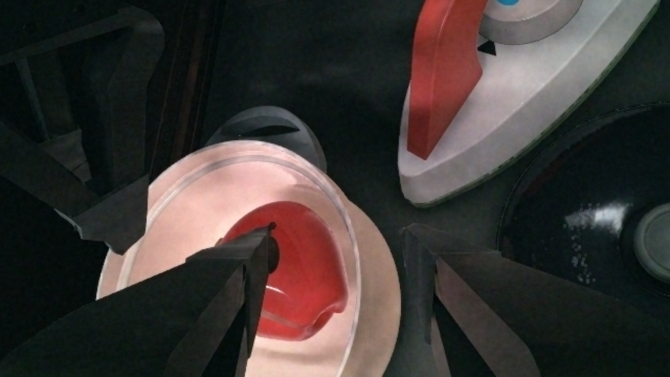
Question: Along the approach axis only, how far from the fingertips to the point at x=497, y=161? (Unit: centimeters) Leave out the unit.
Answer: 7.3

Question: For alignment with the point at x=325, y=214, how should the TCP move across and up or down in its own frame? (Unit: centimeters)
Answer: 0.6 to the left and 5.1 down

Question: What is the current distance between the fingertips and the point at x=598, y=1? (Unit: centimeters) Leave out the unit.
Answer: 13.7

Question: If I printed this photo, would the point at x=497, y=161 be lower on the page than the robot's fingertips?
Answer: no

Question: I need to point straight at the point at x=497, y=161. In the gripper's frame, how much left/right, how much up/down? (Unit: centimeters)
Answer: 6.4 to the right and 1.5 down

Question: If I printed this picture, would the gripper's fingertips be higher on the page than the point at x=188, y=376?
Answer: yes

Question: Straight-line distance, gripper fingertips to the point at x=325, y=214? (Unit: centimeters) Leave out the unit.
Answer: 10.5

